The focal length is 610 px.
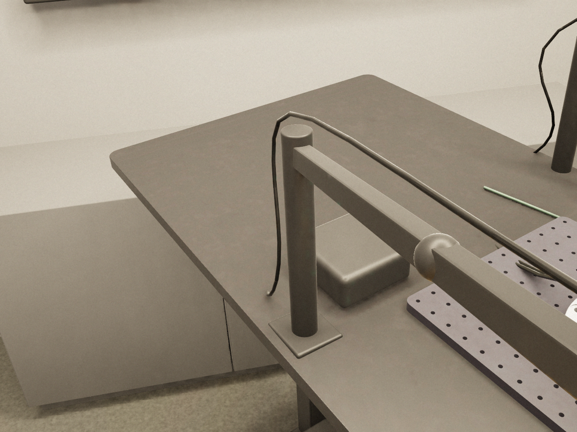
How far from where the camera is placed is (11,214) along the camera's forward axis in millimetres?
1464

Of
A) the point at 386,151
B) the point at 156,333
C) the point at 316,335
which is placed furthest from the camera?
the point at 156,333

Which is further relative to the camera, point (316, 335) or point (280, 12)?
point (280, 12)

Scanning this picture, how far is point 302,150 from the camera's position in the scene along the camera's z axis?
1.901 ft

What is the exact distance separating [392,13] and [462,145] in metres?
0.872

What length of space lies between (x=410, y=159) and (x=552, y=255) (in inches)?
12.62

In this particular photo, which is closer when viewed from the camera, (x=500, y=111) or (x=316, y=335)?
(x=316, y=335)

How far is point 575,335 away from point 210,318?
153.4 centimetres

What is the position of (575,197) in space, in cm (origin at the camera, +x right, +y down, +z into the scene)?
(44.0, -2.9, 94.2)

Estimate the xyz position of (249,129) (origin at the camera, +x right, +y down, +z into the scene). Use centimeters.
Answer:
(-7.6, -16.5, 117.7)

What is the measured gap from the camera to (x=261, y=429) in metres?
1.747

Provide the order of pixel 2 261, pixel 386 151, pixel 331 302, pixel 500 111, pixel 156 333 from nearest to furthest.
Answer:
pixel 331 302, pixel 386 151, pixel 2 261, pixel 156 333, pixel 500 111

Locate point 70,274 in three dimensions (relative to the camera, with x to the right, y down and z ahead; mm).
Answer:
(-559, 150, 1578)

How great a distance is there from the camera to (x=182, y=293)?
1676 millimetres

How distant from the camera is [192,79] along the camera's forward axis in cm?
180.9

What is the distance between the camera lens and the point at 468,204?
93.8cm

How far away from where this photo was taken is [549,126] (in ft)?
5.701

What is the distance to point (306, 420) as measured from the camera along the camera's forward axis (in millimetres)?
1492

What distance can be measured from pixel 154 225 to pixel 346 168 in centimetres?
68.1

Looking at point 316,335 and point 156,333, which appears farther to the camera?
point 156,333

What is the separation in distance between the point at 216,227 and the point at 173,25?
1001 millimetres

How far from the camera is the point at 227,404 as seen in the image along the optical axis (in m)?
1.830
